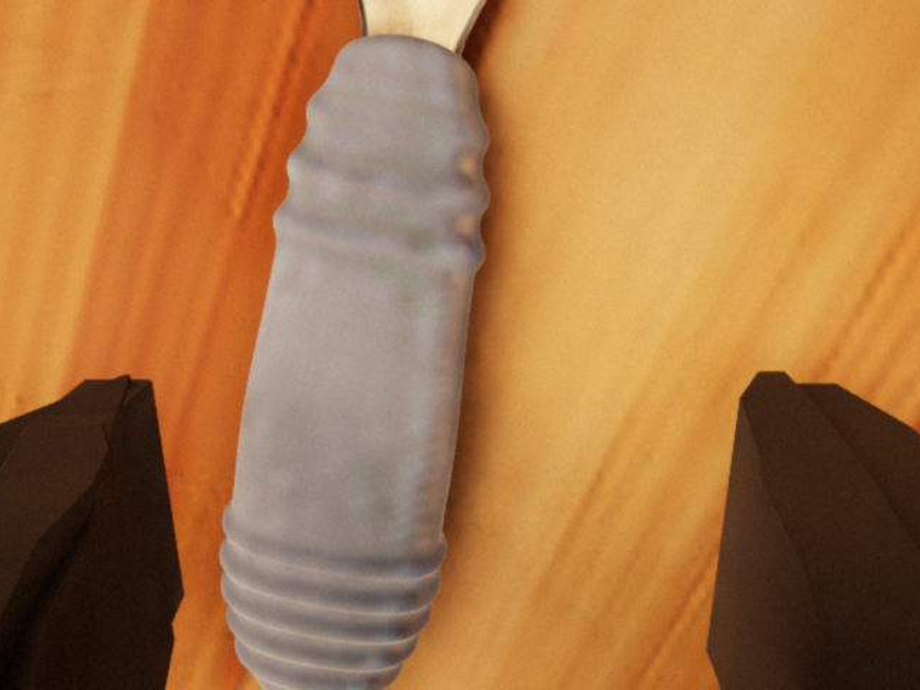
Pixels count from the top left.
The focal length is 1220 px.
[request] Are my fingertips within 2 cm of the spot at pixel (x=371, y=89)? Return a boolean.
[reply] False
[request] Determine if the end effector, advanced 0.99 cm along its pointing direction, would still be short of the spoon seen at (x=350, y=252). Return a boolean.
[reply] True
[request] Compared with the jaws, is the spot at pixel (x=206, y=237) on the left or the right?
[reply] left
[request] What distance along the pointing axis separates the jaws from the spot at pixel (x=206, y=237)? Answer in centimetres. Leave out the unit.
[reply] 3.8
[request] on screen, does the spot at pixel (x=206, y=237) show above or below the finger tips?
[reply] Above
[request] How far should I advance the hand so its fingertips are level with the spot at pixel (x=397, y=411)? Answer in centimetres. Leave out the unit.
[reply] 2.1
